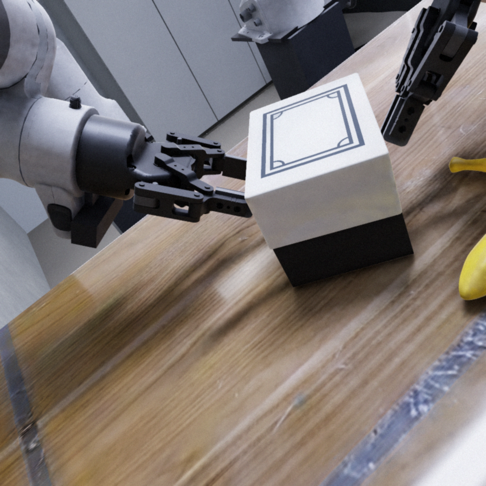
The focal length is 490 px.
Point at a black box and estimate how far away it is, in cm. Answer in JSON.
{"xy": [311, 261], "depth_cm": 44.1}
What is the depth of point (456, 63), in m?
0.36
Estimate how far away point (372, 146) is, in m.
0.38
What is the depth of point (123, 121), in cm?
46.2
